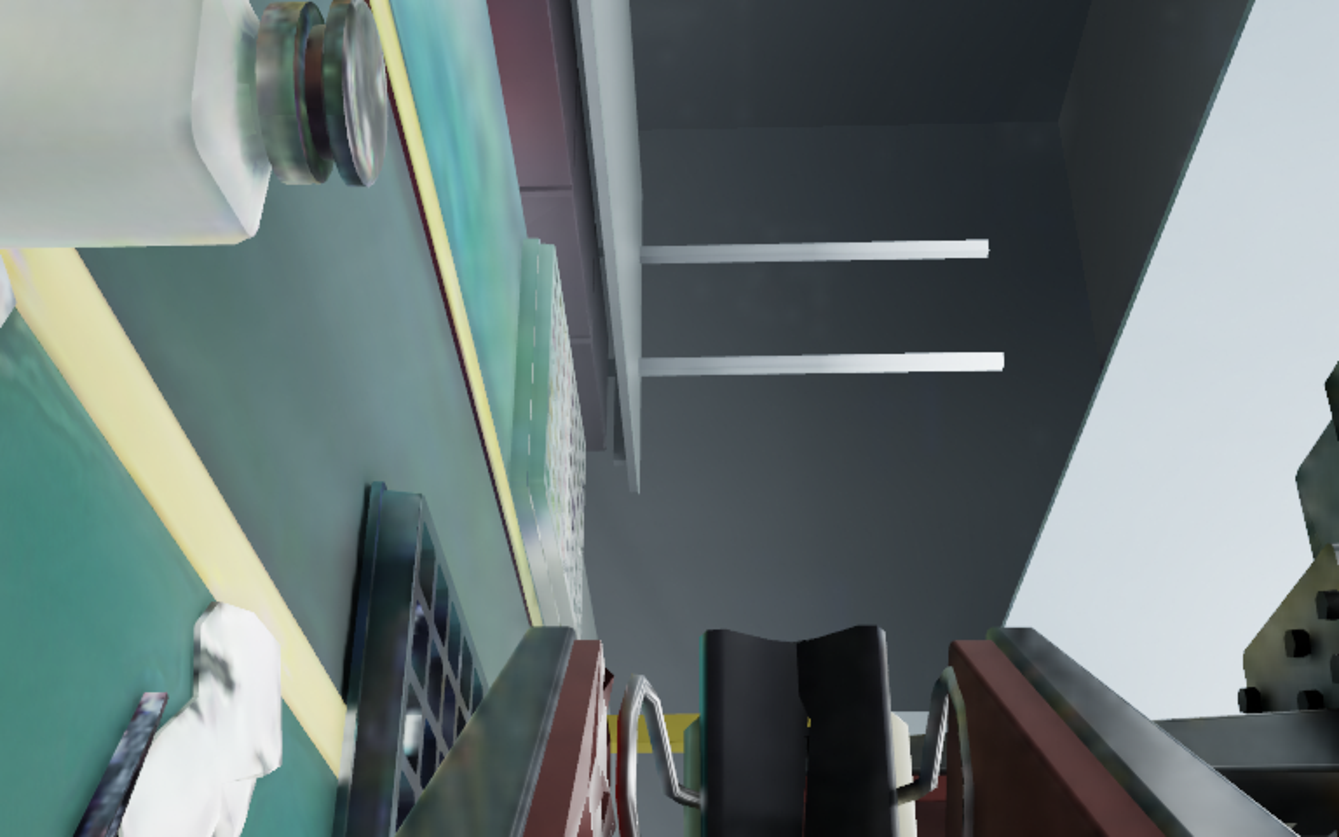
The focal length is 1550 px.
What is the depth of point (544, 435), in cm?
161.8
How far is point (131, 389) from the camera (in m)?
0.543
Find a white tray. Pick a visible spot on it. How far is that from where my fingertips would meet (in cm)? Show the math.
Where the fingertips would meet: pixel (780, 779), depth: about 11.4 cm
White tray: pixel (551, 407), depth: about 168.6 cm
Forward = object depth - fingertip depth = 168.6 - 11.4 = 157.2 cm
Right of the fingertips: about -13.6 cm
Down from the fingertips: about -3.9 cm
Distance = sqrt(forward^2 + right^2 + down^2) = sqrt(157.2^2 + (-13.6)^2 + (-3.9)^2) = 157.8 cm
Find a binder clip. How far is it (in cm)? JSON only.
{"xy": [764, 776], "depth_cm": 13.2}
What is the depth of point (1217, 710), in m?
1.414
